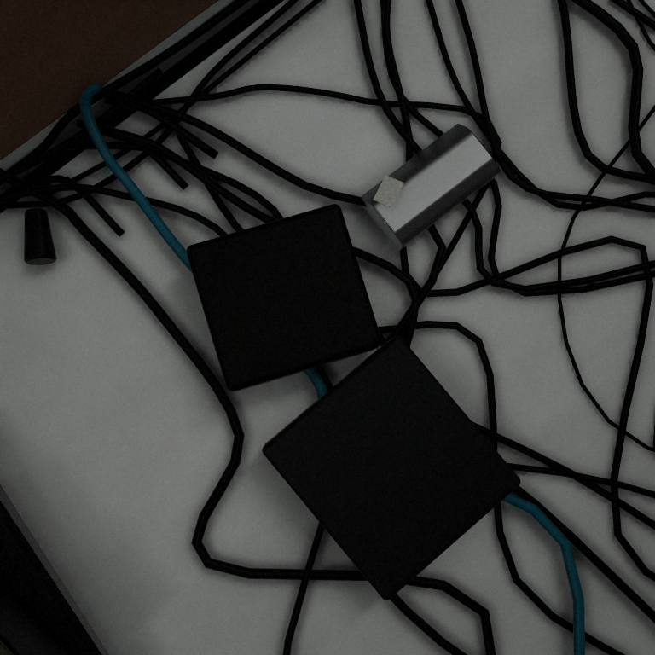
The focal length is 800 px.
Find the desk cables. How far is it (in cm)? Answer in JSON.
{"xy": [43, 248], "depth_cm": 60.2}
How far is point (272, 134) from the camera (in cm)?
64.5
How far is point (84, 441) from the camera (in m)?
0.61
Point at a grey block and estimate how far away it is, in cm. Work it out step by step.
Position in the image: (457, 178)
Opposite edges: (377, 224), (481, 144)
Apparent size = √((481 - 377)² + (224 - 144)²) = 131 px
Real size ≈ 10.2 cm
Depth = focal length · real size / apparent size = 800 · 10.2 / 131 = 62.3 cm
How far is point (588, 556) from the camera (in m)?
0.61
